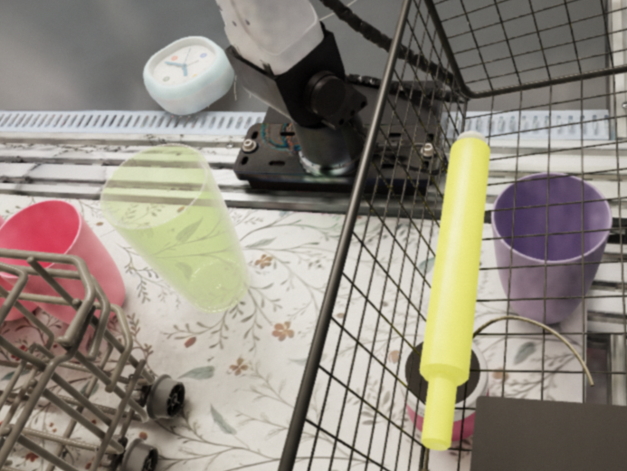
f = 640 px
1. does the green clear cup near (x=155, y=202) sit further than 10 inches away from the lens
Yes
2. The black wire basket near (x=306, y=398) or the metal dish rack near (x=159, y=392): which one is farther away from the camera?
metal dish rack
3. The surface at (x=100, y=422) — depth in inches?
21.1
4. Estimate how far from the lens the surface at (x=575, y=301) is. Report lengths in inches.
17.9
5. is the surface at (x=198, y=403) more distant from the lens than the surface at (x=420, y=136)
No
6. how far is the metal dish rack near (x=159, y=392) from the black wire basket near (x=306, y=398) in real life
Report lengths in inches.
15.0
